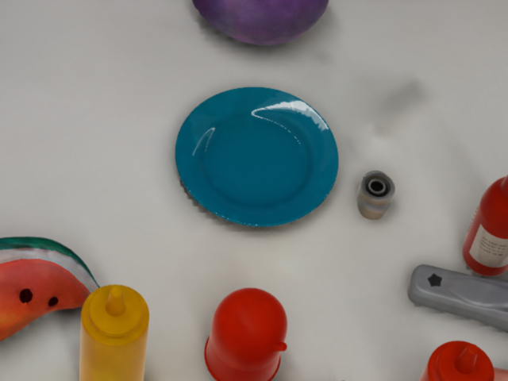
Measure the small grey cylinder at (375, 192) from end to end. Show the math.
Physical size ≈ 2.9 cm
Edges: (364, 217), (384, 173)
Size in the image = sqrt((384 - 364)^2 + (217 - 173)^2) = 48 px
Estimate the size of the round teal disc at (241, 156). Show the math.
Physical size ≈ 9.9 cm
Edges: (175, 156), (337, 156)
Size in the image = 337 - 175 = 162 px
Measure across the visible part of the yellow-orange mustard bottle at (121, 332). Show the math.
Physical size ≈ 3.5 cm
Edges: (80, 332), (147, 333)
Size in the image = sqrt((147 - 80)^2 + (333 - 332)^2) = 67 px
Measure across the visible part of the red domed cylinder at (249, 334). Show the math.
Physical size ≈ 4.1 cm
Edges: (210, 334), (286, 334)
Size in the image = 286 - 210 = 76 px
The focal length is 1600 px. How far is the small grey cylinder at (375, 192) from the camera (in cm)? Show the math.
Distance = focal length * physical size / size in the image = 1600 * 2.9 / 48 = 96.7 cm
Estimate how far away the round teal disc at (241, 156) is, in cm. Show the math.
Distance = focal length * physical size / size in the image = 1600 * 9.9 / 162 = 97.8 cm
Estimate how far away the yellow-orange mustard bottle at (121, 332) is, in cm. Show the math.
Distance = focal length * physical size / size in the image = 1600 * 3.5 / 67 = 83.6 cm
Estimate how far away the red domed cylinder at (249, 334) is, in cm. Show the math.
Distance = focal length * physical size / size in the image = 1600 * 4.1 / 76 = 86.3 cm
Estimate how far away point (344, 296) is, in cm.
93.8
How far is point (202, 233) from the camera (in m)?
0.949
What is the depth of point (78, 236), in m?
0.940
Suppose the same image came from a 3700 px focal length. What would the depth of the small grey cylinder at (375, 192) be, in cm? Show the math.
Distance = focal length * physical size / size in the image = 3700 * 2.9 / 48 = 223.5 cm
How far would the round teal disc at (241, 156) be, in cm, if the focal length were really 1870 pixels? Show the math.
Distance = focal length * physical size / size in the image = 1870 * 9.9 / 162 = 114.3 cm
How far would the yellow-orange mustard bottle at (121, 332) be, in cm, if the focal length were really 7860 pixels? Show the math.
Distance = focal length * physical size / size in the image = 7860 * 3.5 / 67 = 410.6 cm
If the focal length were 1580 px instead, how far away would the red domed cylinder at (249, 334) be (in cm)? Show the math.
Distance = focal length * physical size / size in the image = 1580 * 4.1 / 76 = 85.2 cm
